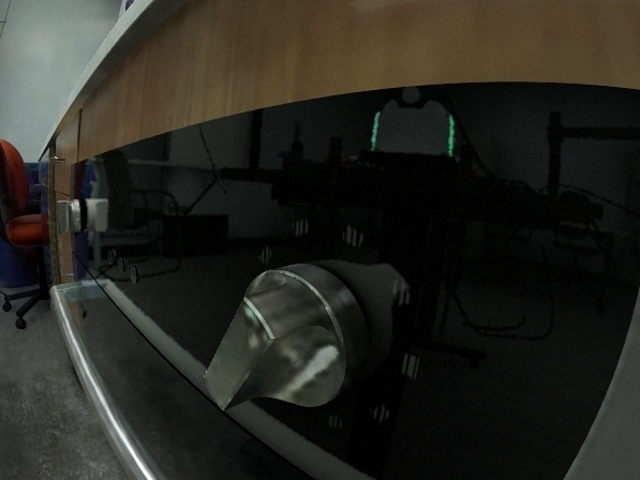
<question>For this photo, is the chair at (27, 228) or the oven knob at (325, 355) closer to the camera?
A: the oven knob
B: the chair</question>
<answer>A</answer>
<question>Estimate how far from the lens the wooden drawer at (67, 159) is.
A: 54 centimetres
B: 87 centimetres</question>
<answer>A</answer>
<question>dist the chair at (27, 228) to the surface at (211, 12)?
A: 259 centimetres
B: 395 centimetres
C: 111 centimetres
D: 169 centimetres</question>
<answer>D</answer>
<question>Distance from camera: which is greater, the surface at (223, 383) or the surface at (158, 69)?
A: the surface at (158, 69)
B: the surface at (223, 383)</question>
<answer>A</answer>
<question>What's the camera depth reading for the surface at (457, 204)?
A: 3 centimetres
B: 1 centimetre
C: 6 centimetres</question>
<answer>C</answer>
